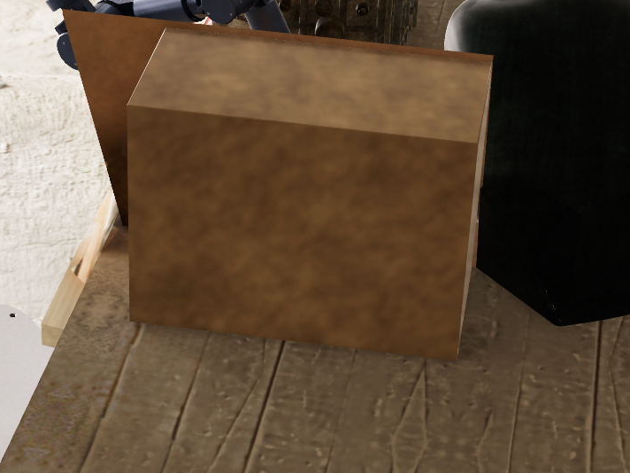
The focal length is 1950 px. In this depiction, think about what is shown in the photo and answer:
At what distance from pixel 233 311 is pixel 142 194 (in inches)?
9.02

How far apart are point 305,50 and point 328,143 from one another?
233 millimetres

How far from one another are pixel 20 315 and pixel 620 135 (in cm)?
114.6

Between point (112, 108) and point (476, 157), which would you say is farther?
point (112, 108)

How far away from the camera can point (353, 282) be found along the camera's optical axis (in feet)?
9.291

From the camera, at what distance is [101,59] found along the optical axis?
9.817 feet

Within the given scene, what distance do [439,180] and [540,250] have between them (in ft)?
1.131

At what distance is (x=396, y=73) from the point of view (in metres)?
2.847

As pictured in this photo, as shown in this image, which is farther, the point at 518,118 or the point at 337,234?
the point at 518,118

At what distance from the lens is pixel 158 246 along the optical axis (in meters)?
2.852

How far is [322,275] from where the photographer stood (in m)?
2.835

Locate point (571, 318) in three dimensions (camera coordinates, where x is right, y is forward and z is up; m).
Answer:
(0.394, 2.985, -0.126)

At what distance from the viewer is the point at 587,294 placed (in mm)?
3016

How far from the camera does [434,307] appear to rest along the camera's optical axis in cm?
283.4

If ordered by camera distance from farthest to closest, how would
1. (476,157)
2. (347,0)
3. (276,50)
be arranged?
(347,0)
(276,50)
(476,157)

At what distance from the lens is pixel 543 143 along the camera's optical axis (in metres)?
2.993

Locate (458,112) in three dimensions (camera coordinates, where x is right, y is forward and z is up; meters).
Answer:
(0.204, 2.754, 0.176)
